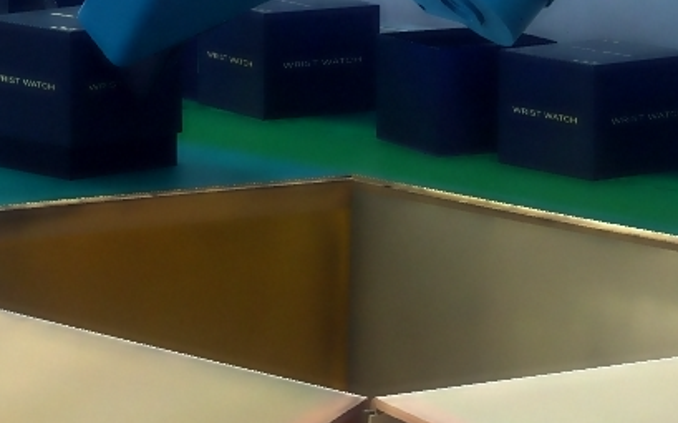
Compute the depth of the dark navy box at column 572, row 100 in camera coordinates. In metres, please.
3.03

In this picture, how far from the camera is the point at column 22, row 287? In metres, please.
2.44

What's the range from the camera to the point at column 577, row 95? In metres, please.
3.02

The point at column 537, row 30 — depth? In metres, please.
3.56

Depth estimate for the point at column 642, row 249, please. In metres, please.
2.39

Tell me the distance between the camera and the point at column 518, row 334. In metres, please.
2.47

